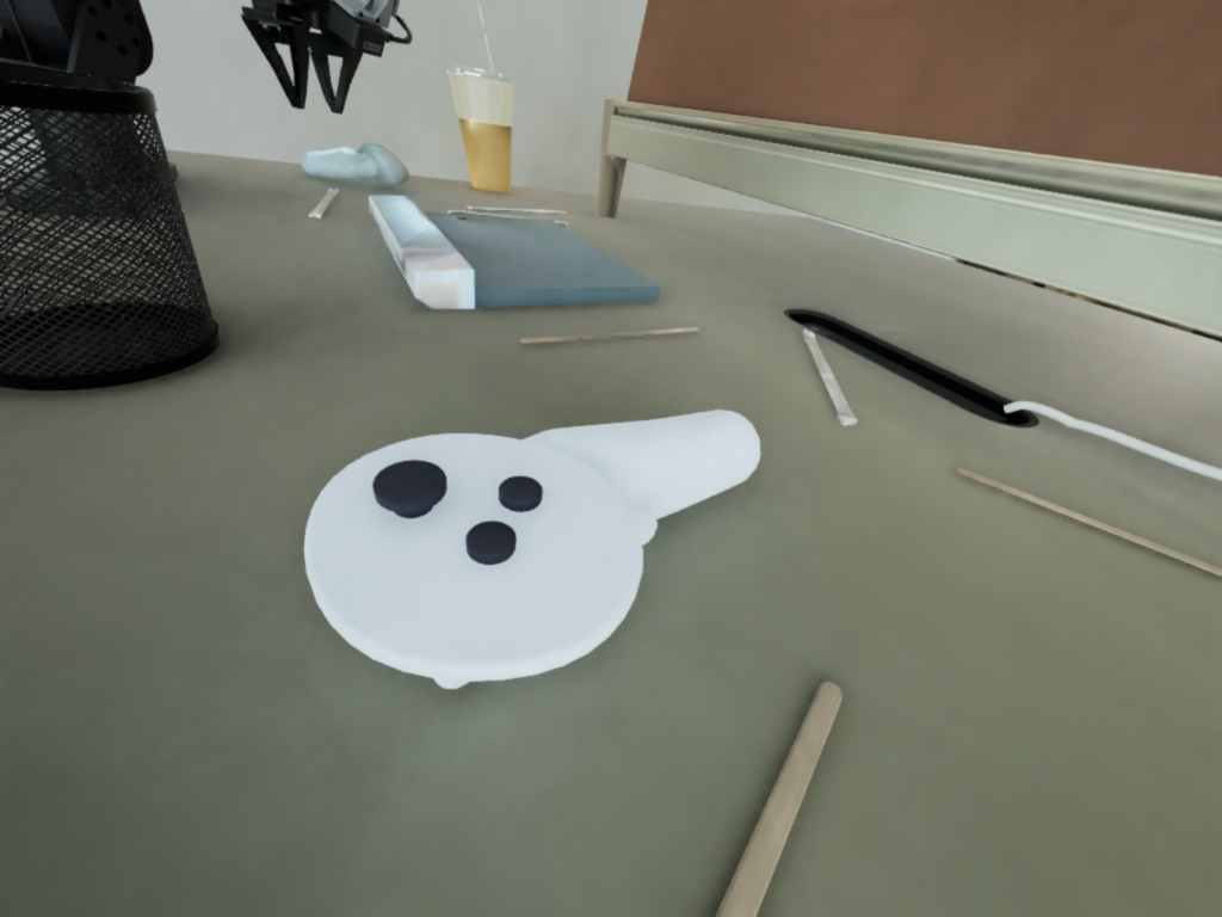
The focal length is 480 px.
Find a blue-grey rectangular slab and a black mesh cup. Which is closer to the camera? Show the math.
Blue-grey rectangular slab: pixel (443, 278), depth ≈ 30.2 cm
Black mesh cup: pixel (65, 345), depth ≈ 20.8 cm
Depths: 20.8 < 30.2
Closer: black mesh cup
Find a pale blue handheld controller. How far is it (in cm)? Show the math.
Position in the image: (375, 164)
Edge pixels: (304, 153), (407, 170)
Apparent size = √((407 − 304)² + (170 − 153)²) = 104 px
True size ≈ 13.1 cm
Distance = focal length × true size / apparent size = 480 × 13.1 / 104 = 60.5 cm
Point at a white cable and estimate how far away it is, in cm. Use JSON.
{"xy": [1062, 419], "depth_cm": 29.4}
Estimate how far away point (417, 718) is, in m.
0.109
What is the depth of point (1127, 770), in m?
0.125
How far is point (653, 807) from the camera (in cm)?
10.2
